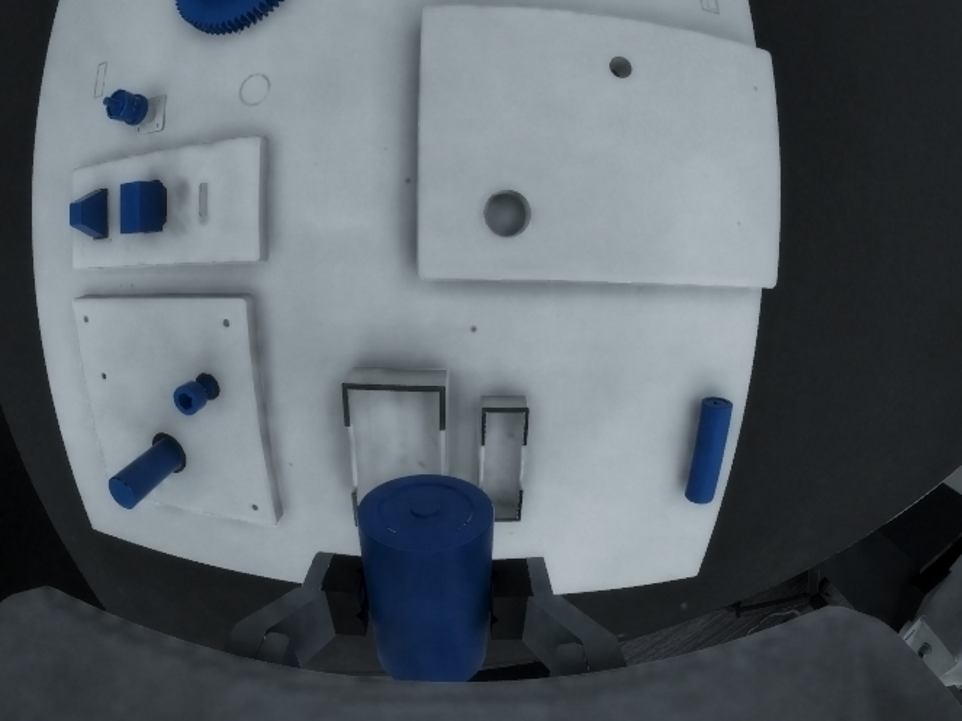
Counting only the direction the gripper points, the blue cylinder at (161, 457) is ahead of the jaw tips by 5.7 cm.
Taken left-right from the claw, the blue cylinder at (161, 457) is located 12.9 cm to the left.
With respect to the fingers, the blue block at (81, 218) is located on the left.
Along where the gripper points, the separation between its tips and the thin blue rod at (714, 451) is 6.0 cm.
